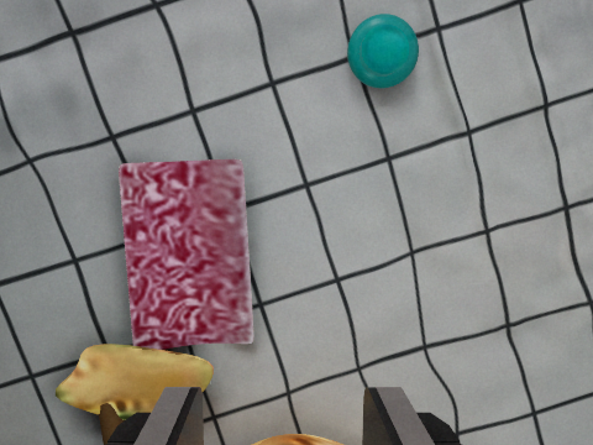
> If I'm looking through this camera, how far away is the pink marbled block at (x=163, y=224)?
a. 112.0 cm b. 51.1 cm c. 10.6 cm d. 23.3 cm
d. 23.3 cm
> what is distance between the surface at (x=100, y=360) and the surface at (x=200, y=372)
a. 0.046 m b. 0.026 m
a. 0.046 m
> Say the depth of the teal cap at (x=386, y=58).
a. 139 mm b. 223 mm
b. 223 mm
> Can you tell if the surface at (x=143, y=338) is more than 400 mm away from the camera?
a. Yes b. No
b. No
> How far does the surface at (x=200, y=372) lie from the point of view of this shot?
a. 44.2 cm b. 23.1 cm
b. 23.1 cm
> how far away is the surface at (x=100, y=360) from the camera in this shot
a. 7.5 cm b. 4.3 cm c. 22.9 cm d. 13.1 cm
c. 22.9 cm
